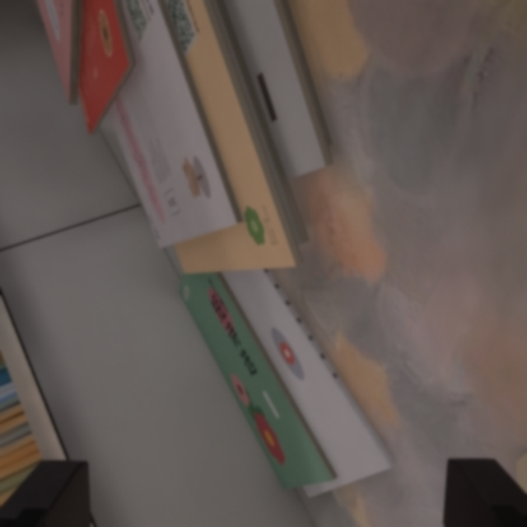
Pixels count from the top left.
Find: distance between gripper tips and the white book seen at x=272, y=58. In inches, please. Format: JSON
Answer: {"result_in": 7.5}
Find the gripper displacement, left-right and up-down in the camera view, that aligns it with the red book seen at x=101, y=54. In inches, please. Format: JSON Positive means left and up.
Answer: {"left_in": 5.1, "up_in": 6.6}
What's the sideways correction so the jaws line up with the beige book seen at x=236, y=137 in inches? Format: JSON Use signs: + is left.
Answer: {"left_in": 0.6}
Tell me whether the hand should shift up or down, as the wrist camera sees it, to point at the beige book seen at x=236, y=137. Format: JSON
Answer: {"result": "up"}
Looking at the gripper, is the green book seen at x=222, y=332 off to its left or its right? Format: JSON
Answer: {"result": "left"}
